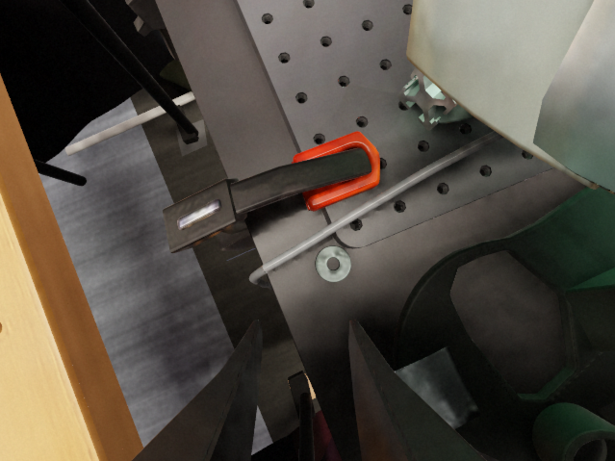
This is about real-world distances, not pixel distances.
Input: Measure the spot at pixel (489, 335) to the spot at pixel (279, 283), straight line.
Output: 12.1 centimetres
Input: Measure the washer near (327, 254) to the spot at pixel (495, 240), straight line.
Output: 9.3 centimetres
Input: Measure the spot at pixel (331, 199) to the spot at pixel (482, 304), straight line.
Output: 10.6 centimetres
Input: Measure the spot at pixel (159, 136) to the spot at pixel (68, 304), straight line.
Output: 106.8 centimetres
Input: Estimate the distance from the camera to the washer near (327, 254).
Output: 14.6 centimetres
